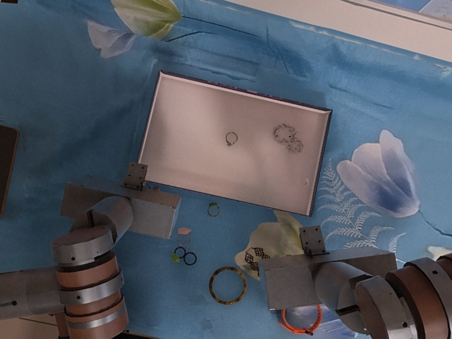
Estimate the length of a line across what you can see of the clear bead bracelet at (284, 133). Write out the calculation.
Physical span: about 6.0 cm
Opposite edges: (275, 126), (302, 148)
Apparent span = sqrt((302 - 275)^2 + (148 - 126)^2) = 35 px
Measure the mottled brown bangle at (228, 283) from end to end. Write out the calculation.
Physical span: about 6.4 cm
Opposite edges: (214, 299), (241, 271)
Apparent span = sqrt((241 - 214)^2 + (299 - 271)^2) = 39 px
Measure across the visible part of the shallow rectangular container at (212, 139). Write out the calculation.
Physical span: about 31.6 cm
Opposite edges: (146, 124), (321, 164)
Apparent span = sqrt((321 - 146)^2 + (164 - 124)^2) = 180 px
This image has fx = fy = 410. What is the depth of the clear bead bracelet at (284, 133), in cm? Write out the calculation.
Distance from the camera = focal length * physical span / apparent span = 410 * 6.0 / 35 = 70.3 cm
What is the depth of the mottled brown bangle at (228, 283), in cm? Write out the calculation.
Distance from the camera = focal length * physical span / apparent span = 410 * 6.4 / 39 = 67.3 cm
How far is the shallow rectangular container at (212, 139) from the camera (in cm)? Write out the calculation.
Distance from the camera = focal length * physical span / apparent span = 410 * 31.6 / 180 = 72.0 cm
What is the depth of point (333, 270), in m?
0.396
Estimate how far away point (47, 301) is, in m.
0.382
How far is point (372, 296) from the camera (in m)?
0.293
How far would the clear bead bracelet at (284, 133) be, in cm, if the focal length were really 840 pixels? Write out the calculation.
Distance from the camera = focal length * physical span / apparent span = 840 * 6.0 / 35 = 144.0 cm
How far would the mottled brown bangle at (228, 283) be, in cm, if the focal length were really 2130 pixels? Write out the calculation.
Distance from the camera = focal length * physical span / apparent span = 2130 * 6.4 / 39 = 349.5 cm
